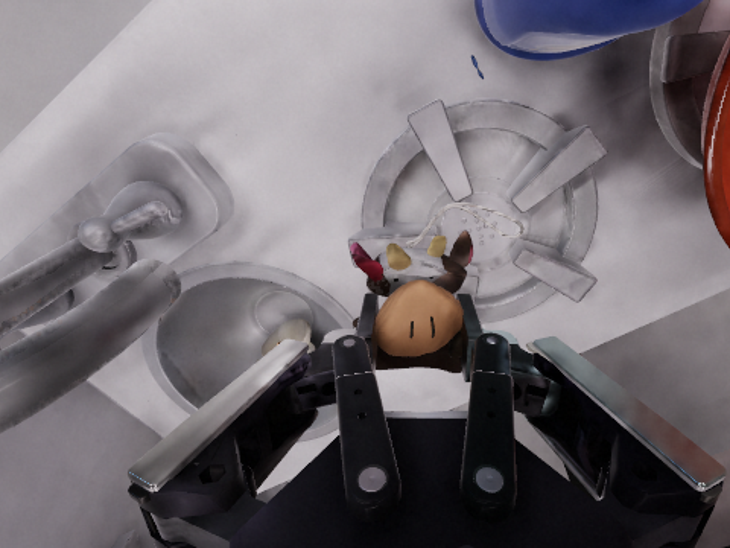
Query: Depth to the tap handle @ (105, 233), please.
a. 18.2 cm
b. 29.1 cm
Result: a
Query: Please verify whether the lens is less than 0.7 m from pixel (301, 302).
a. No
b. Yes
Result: b
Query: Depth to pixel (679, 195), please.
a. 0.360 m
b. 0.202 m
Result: b
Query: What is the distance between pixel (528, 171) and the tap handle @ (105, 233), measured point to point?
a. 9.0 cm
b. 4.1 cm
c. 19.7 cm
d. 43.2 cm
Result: c
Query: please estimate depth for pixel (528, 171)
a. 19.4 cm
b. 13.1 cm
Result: a
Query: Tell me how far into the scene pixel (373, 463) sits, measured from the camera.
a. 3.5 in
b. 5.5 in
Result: a
